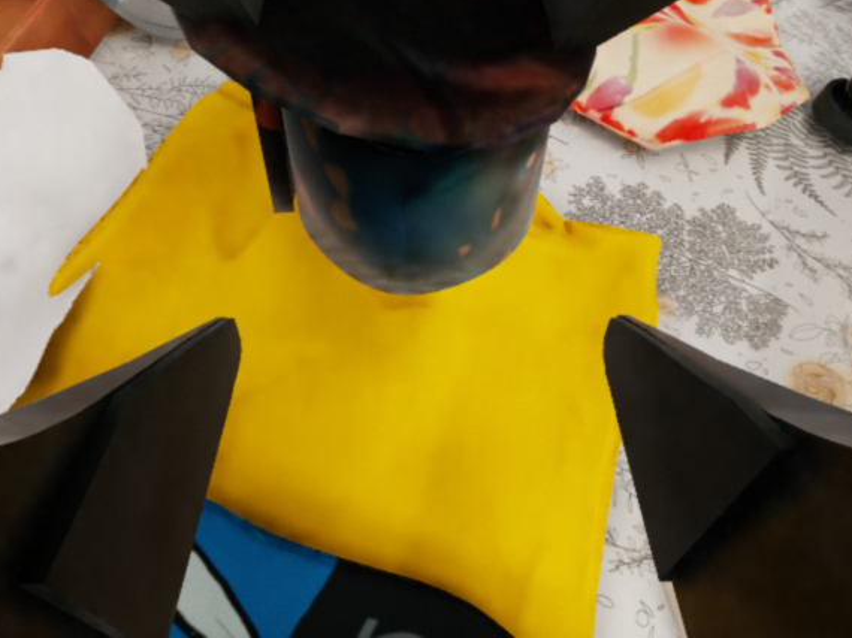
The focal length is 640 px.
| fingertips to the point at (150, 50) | 31.8 cm |
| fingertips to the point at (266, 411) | 15.3 cm |
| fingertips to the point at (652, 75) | 28.5 cm |
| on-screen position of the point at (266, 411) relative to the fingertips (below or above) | below |
